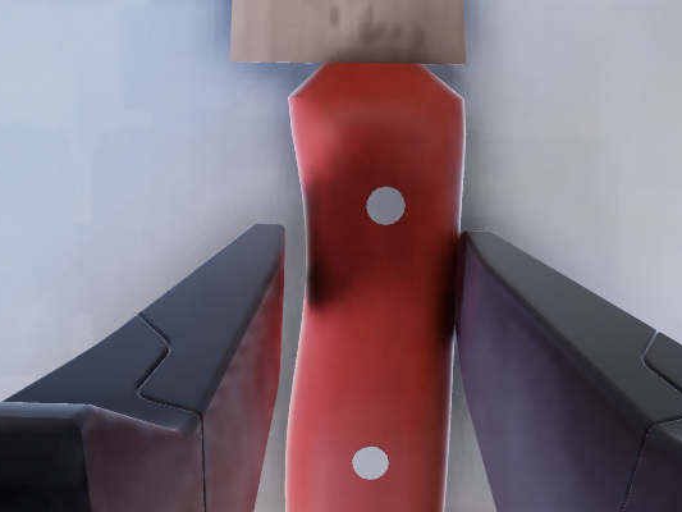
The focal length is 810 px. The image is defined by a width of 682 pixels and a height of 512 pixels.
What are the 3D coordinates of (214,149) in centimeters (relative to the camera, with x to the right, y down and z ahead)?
(-1.8, -1.6, 11.8)

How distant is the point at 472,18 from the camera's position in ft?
0.387

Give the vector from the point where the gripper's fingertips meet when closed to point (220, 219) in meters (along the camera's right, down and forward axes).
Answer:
(-0.020, -0.006, 0.009)

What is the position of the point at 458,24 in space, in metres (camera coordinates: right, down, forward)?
(0.015, -0.029, 0.104)

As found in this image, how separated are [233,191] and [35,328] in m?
0.036

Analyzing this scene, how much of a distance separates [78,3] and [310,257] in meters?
0.048

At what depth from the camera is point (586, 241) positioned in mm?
128

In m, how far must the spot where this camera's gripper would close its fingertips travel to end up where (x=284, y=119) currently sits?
0.024

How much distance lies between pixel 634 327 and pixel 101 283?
0.076 meters

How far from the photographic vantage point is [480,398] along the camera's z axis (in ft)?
0.317

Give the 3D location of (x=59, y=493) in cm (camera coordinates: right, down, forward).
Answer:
(-1.3, 1.1, 3.6)

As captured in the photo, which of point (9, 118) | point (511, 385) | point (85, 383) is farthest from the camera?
point (9, 118)

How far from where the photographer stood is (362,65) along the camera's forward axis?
10.1 centimetres

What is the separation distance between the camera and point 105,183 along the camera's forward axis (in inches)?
4.60

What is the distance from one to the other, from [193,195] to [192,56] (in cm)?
2.0

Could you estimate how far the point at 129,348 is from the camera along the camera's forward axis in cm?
6.8

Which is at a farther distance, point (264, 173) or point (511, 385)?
point (264, 173)

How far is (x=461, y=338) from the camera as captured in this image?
4.13 inches

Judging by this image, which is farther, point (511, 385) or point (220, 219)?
point (220, 219)

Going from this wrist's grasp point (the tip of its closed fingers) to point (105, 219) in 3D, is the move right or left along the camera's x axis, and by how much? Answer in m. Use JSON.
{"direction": "left", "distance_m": 0.036}

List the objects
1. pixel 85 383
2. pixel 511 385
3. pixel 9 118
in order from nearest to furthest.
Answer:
pixel 85 383, pixel 511 385, pixel 9 118

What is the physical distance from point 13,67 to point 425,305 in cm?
6.5

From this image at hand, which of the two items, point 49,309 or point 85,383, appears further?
point 49,309

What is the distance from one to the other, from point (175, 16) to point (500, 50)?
47 mm

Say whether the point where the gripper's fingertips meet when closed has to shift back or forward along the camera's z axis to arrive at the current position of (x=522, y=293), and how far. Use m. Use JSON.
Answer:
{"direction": "back", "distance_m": 0.026}

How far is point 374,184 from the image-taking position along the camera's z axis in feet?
0.331

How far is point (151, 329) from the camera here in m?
0.072
